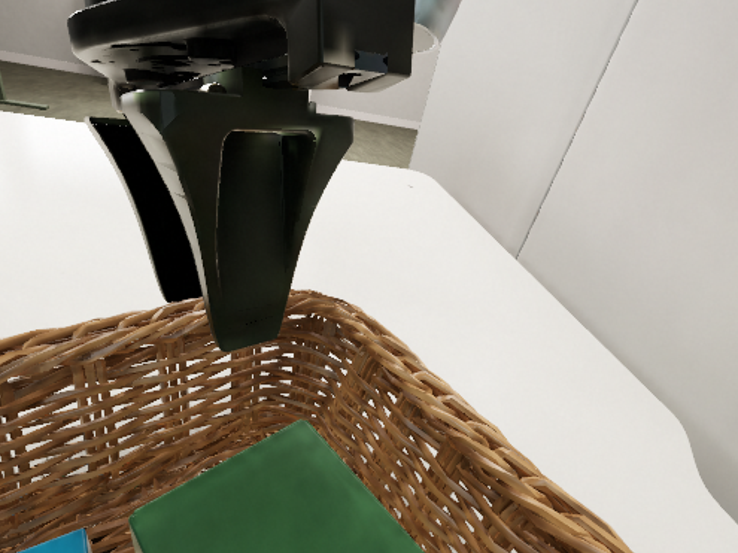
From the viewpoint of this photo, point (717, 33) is 304 millimetres away.
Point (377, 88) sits 85 millimetres from the camera.
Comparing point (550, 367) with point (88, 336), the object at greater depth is point (550, 367).
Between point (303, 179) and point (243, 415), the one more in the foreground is point (303, 179).
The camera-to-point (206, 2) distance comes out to 80 millimetres.
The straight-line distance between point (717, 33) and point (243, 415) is 382 millimetres.
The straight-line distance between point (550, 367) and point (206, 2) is 276 millimetres.
